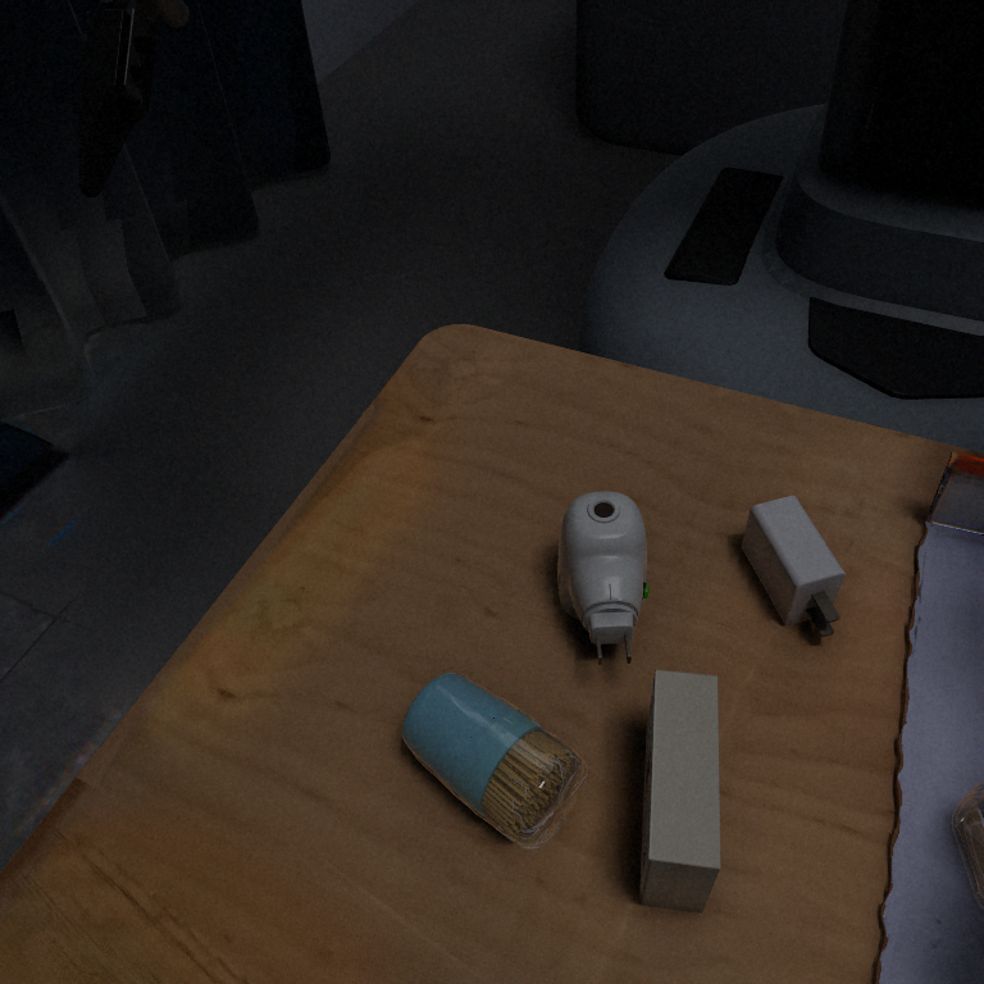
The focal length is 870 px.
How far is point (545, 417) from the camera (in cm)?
50.1
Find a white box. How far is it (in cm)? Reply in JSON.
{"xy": [695, 841], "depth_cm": 29.1}
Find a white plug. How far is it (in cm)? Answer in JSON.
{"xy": [598, 600], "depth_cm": 37.0}
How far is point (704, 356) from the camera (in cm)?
65.6
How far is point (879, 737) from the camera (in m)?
0.366
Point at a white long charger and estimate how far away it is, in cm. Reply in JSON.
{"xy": [782, 555], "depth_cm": 38.7}
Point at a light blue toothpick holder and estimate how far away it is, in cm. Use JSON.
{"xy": [455, 701], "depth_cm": 34.6}
